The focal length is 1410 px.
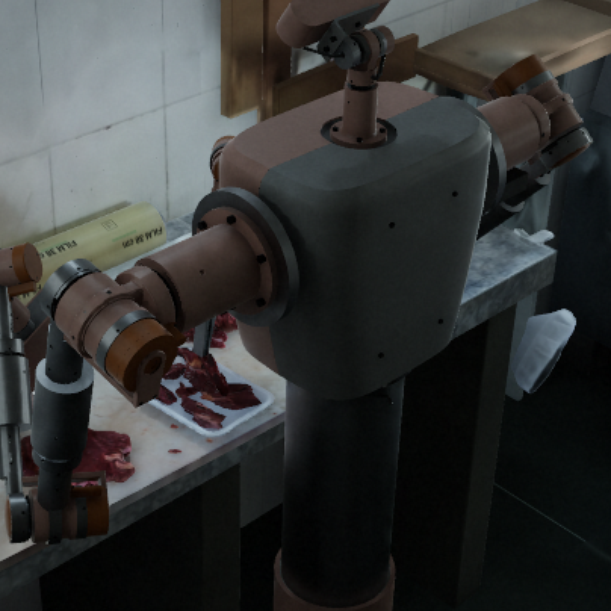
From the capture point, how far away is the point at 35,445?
1.659 m

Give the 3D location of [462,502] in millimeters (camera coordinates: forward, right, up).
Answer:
(2978, 328, -414)

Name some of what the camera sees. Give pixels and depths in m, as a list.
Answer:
- beef strip (210, 369): 2.181 m

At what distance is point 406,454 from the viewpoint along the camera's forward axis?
3054 millimetres

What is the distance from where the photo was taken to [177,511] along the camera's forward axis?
2360 mm

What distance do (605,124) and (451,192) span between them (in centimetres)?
197.3

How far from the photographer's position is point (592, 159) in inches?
141.44

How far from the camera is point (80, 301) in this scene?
1.480 metres

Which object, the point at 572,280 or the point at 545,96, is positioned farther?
the point at 572,280

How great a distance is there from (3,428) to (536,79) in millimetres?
849

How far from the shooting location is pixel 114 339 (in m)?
1.451

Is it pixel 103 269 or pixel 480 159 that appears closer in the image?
pixel 480 159

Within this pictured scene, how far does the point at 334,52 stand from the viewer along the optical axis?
63.28 inches

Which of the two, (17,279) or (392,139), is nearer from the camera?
(392,139)

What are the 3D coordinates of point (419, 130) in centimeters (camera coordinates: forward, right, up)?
(168.9, 13.6, 20.9)

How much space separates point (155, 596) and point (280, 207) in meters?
1.170

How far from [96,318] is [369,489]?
1.879 feet

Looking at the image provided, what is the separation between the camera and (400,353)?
175.1cm
